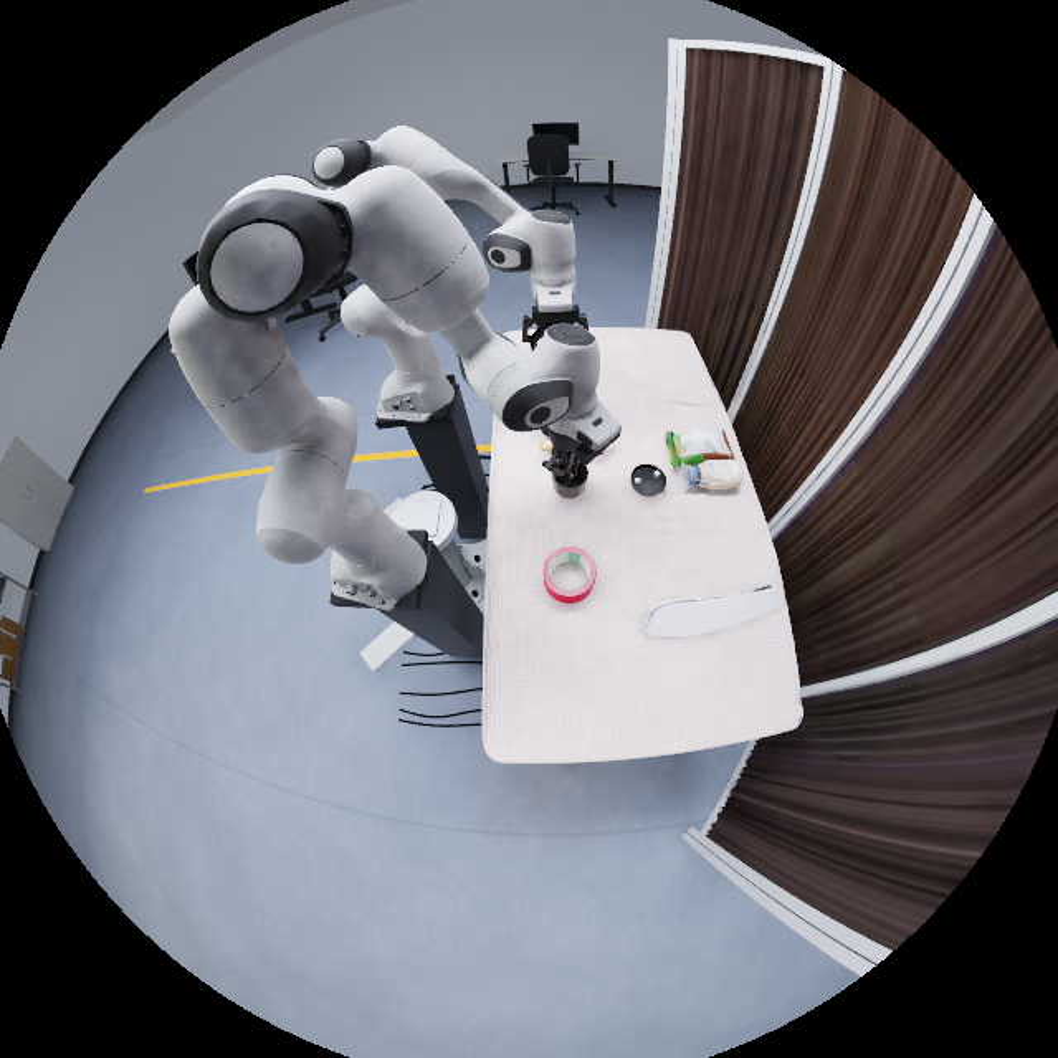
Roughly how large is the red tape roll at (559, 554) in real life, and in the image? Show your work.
Real span ~ 10.5 cm
Edges: (569, 547), (569, 603)
Apparent span = 603 - 547 = 56 px
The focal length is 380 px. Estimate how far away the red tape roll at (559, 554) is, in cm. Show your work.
Depth = focal length * real span / apparent span = 380 * 10.5 / 56 = 71.2 cm
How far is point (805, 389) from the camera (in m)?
0.833
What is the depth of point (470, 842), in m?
1.047
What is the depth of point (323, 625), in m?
1.472
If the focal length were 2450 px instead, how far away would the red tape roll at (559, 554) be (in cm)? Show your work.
Depth = focal length * real span / apparent span = 2450 * 10.5 / 56 = 459.4 cm
